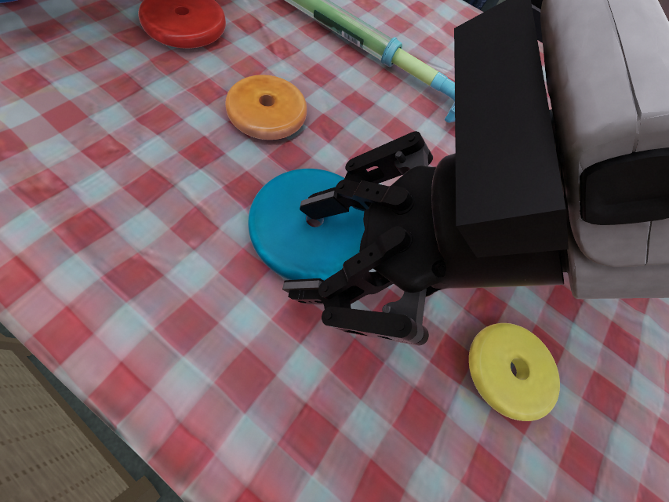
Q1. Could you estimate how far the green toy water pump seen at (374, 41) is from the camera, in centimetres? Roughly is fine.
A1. 38

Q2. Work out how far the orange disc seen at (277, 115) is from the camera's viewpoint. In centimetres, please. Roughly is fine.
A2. 31

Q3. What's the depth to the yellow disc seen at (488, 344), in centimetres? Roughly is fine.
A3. 25

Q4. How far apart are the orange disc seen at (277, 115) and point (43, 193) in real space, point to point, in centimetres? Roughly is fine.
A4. 22

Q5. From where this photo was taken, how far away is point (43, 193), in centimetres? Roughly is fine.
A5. 25

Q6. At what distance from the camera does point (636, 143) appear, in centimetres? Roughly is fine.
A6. 7

